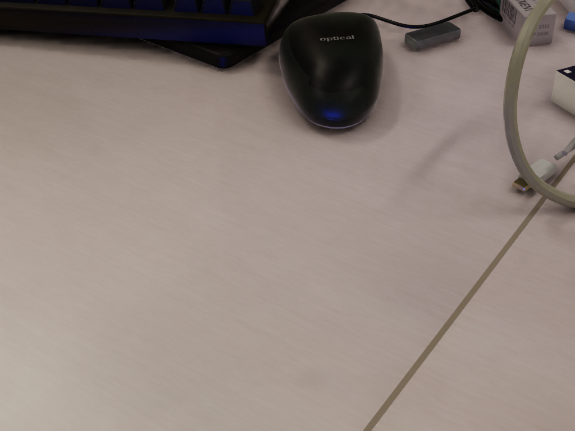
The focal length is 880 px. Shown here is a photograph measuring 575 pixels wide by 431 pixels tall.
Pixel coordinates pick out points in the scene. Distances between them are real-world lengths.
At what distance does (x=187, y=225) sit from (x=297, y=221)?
0.055 metres

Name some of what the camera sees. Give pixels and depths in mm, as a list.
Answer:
- black computer mouse (337, 55): 501 mm
- grey cable (512, 146): 417 mm
- grey memory stick (419, 38): 574 mm

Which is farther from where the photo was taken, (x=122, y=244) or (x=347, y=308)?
(x=122, y=244)

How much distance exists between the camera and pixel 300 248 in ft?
1.381

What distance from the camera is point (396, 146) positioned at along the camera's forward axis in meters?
0.488

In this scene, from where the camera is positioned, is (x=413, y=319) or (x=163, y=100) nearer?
(x=413, y=319)

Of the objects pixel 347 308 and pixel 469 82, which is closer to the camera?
pixel 347 308

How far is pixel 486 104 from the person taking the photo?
52.2cm

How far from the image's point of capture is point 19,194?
0.462m

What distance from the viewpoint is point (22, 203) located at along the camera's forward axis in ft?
1.495

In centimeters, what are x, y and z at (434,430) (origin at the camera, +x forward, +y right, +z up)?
(33.3, 5.6, -8.2)

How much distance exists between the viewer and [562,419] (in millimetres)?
336

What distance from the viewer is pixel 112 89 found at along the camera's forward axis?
548 millimetres

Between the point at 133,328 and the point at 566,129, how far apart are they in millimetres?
272

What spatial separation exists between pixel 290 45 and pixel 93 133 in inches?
5.06

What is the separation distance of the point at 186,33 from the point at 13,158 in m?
0.146

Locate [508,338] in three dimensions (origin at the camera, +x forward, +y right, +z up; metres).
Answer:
(0.370, 0.093, -0.052)

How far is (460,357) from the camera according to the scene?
1.189 ft
